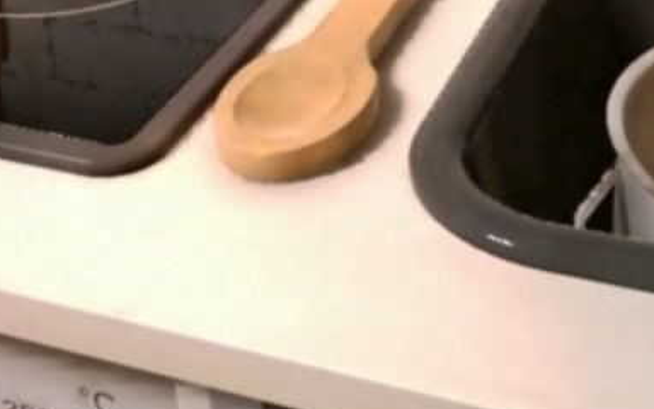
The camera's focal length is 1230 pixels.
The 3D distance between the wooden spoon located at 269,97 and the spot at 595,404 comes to 11.7 cm.
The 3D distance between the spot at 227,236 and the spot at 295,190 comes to 2.2 cm.
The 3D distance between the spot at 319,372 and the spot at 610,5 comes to 19.9 cm.
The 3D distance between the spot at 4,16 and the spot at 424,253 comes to 15.3 cm.
